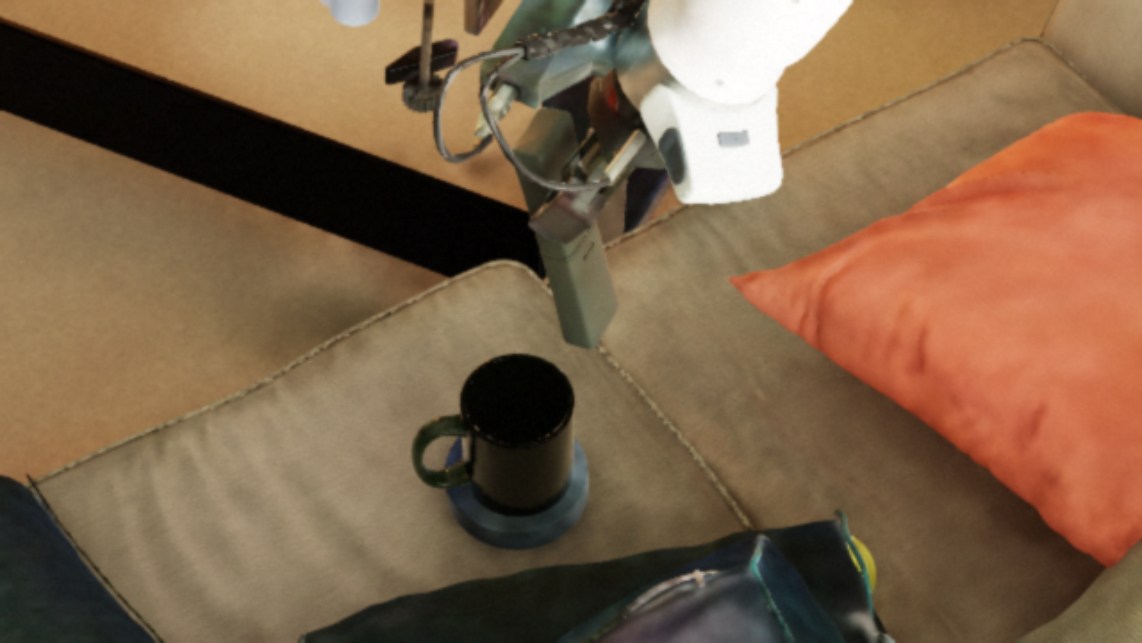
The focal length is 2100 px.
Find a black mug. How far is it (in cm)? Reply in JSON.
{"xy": [518, 399], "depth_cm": 157.8}
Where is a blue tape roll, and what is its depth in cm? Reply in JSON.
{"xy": [473, 515], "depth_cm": 156.8}
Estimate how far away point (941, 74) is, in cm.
253.0
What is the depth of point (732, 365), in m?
1.722
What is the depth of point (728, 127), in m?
1.206
